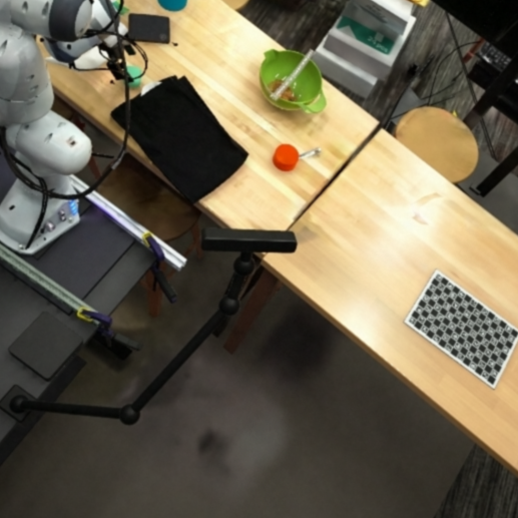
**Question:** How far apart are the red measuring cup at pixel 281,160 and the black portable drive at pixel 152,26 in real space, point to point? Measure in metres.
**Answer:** 0.57

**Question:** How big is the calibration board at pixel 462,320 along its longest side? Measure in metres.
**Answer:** 0.30

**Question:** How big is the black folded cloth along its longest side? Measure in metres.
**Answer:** 0.36

